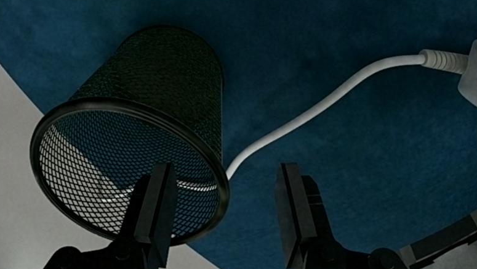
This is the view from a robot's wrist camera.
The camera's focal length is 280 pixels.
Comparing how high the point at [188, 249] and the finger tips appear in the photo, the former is lower.
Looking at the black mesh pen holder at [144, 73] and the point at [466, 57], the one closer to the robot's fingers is the black mesh pen holder at [144, 73].
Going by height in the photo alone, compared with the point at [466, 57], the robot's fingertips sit lower.
